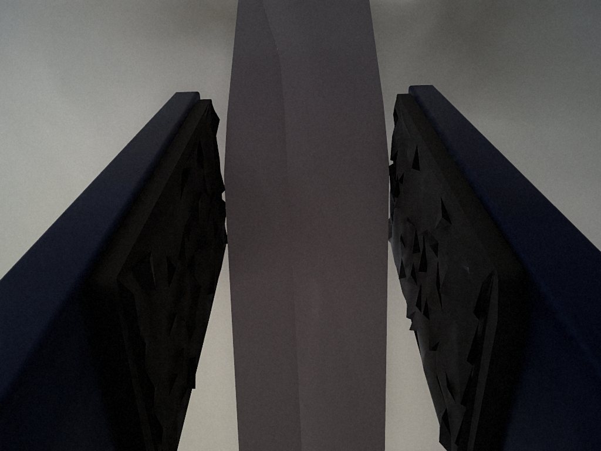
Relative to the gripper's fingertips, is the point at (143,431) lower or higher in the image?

In the image, the point at (143,431) appears lower than the gripper's fingertips.

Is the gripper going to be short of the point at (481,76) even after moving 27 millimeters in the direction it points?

Yes

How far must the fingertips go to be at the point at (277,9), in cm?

3.0 centimeters.

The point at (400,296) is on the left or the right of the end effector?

right

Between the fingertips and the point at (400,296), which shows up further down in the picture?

The point at (400,296) is further down in the picture.

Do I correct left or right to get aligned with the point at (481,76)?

Pretty sure it's right.

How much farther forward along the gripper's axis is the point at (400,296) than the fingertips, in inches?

Still 0.9 inches.

